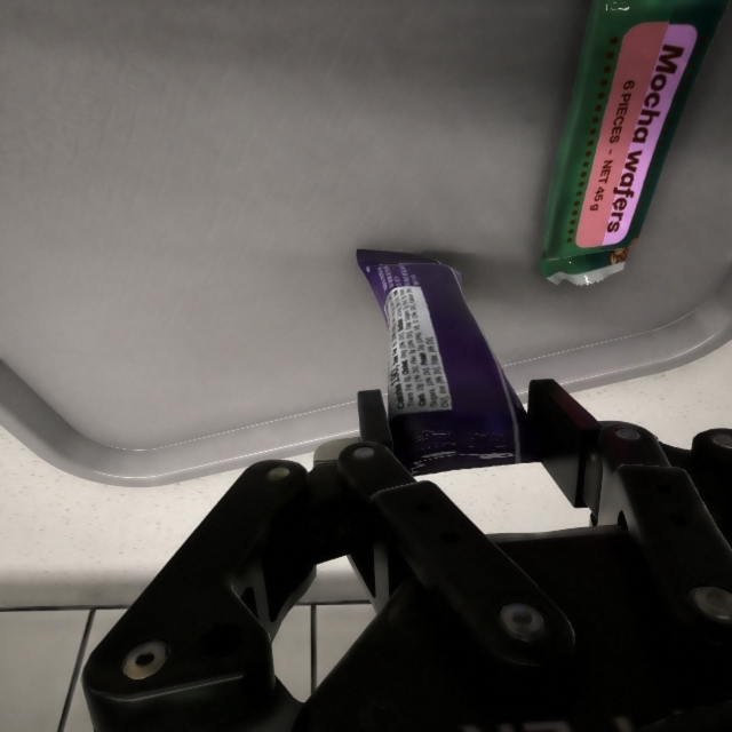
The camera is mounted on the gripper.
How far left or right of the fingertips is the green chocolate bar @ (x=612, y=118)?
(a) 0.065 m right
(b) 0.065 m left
a
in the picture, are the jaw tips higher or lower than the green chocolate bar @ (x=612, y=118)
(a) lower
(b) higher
a
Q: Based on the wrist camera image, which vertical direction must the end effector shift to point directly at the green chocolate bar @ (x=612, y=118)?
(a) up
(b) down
a
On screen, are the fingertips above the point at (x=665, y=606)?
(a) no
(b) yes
b
